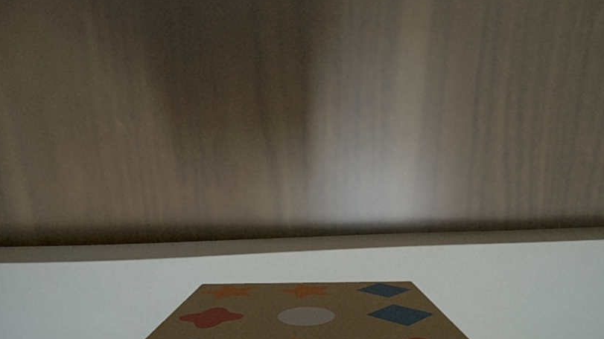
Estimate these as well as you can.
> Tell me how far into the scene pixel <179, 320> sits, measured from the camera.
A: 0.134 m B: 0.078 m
B: 0.078 m
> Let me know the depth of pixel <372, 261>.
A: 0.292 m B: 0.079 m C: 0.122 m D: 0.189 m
D: 0.189 m
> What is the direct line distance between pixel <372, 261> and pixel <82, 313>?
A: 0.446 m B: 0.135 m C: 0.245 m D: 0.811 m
B: 0.135 m
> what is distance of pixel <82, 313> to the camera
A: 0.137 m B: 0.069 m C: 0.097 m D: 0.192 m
D: 0.192 m
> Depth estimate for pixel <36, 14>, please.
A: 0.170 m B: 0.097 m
A: 0.170 m
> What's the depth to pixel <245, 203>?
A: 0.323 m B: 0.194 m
B: 0.194 m
